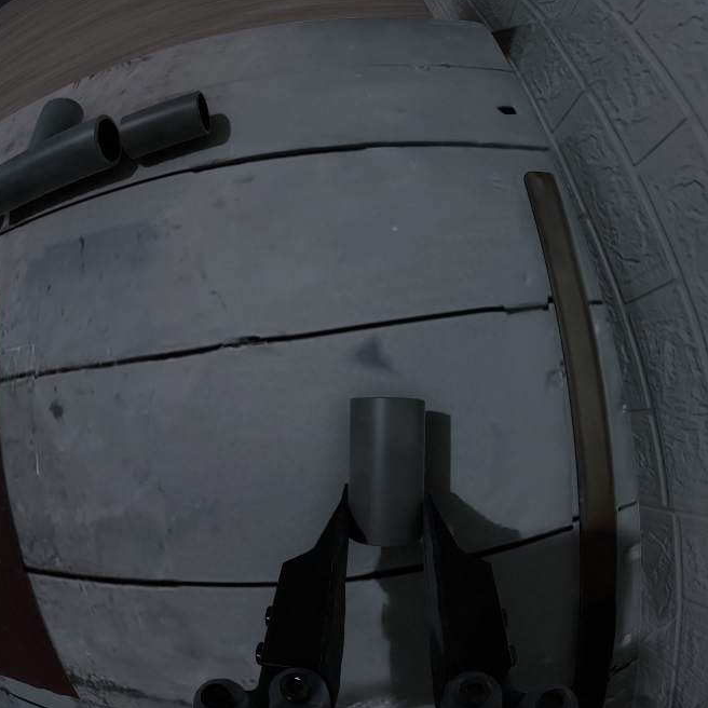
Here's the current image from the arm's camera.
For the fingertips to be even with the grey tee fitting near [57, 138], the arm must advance 5 cm.
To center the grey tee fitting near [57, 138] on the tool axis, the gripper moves 15 cm left and 13 cm up.
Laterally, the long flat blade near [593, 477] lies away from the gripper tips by 8 cm right.
